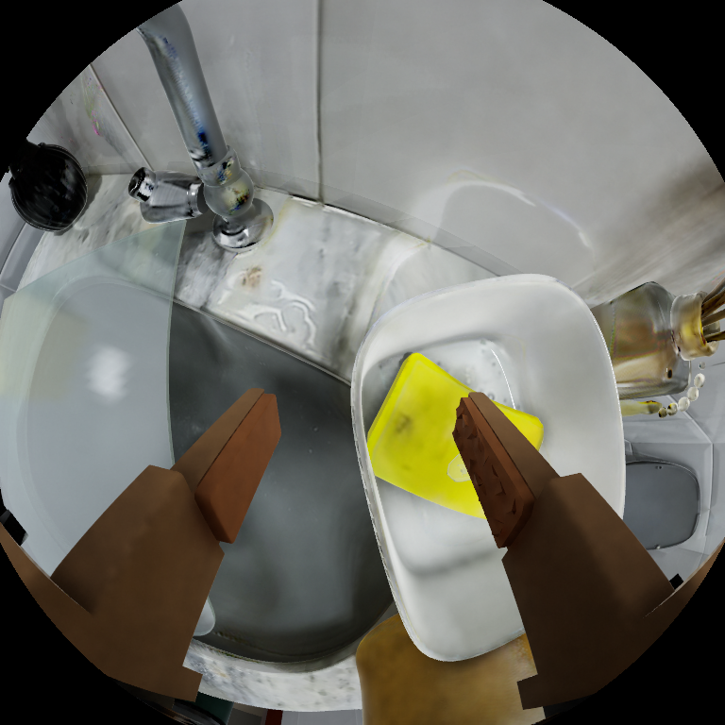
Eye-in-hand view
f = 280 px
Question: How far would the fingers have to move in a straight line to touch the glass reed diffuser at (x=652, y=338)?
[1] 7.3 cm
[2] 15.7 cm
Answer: 2

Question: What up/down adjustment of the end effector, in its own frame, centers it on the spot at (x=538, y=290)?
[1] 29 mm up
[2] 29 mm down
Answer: 1

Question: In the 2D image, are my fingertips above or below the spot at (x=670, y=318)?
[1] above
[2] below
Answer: 2

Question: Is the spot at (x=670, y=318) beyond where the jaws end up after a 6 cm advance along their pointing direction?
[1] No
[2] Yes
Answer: 1

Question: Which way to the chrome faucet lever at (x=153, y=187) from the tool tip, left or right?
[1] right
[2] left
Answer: 2

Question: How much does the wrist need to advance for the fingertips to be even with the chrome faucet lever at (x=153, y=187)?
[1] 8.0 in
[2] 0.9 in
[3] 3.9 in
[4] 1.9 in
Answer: 3

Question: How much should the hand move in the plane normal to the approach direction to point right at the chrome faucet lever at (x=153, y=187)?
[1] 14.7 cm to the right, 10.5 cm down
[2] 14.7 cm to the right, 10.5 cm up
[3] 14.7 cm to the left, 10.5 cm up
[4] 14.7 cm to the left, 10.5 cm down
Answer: 3

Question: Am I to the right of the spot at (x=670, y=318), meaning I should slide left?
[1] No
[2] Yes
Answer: 1

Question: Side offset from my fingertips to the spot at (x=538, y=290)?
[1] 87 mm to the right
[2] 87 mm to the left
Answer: 1

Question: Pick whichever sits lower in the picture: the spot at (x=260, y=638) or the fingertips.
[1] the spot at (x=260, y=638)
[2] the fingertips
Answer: 1

